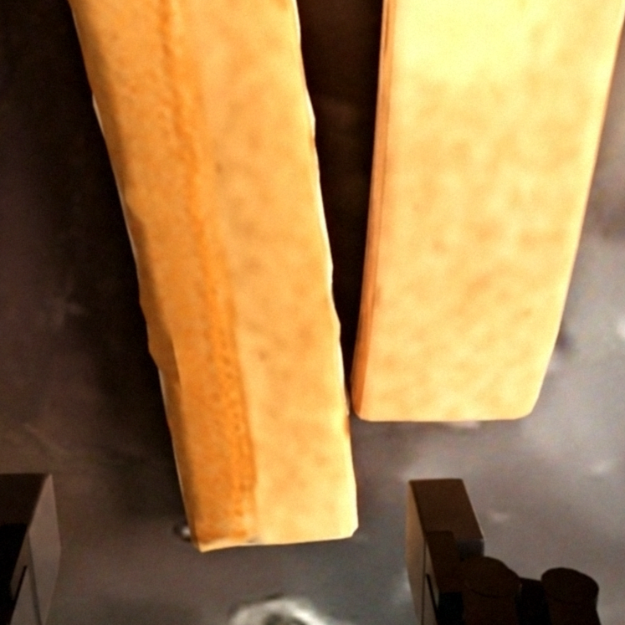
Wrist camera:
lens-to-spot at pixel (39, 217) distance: 0.228 m
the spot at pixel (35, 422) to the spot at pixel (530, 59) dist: 0.127 m
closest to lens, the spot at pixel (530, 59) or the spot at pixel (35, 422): the spot at pixel (530, 59)
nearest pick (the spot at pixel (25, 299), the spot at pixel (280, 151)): the spot at pixel (280, 151)
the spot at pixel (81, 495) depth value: 0.262 m
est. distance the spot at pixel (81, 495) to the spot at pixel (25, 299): 0.051 m
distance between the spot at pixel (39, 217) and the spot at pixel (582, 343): 0.114 m
